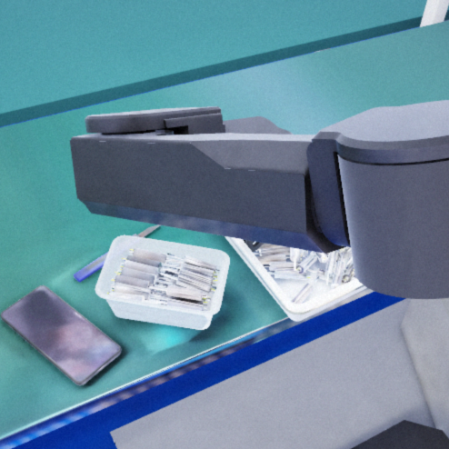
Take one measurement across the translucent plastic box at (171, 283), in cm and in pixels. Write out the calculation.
Actual size ≈ 17.8 cm
Edge pixels: (100, 272), (223, 292)
Size in the image = √((223 − 100)² + (292 − 272)²) = 125 px
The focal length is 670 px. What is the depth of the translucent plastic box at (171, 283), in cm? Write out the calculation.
Depth = focal length × actual size / size in the image = 670 × 17.8 / 125 = 95.4 cm
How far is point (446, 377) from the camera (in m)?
1.694
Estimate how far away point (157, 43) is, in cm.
149.8
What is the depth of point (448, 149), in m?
0.390
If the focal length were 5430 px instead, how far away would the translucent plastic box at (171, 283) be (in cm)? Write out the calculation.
Depth = focal length × actual size / size in the image = 5430 × 17.8 / 125 = 773.2 cm
